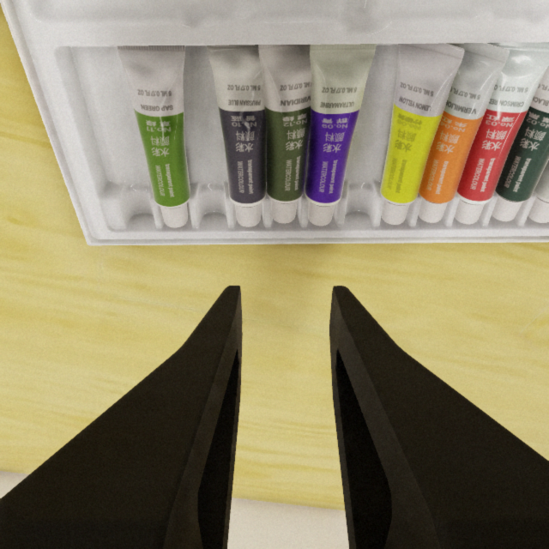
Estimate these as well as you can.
Under 100 millimeters from the camera, the lemon yellow paint tube at <415, 82>?
(A) No (B) Yes
(A)
Checking: how far is the violet blue paint tube at <334, 117> from my camera right now?
(A) 166 millimeters (B) 390 millimeters (C) 255 millimeters
(A)
the dark blue paint tube at <232, 79> vs point <265, 505>, which is further away
(A) the dark blue paint tube at <232, 79> (B) point <265, 505>
(B)
If you measured from the camera, would the green paint tube at <158, 94> or point <20, 231> be closer?
(A) point <20, 231> (B) the green paint tube at <158, 94>
(B)
Is it point <346, 539> or point <101, 418> that's farther from the camera?
(A) point <101, 418> (B) point <346, 539>
(B)
Find out if point <474, 275> is farther than 100 millimeters from the camera
(A) Yes (B) No
(A)
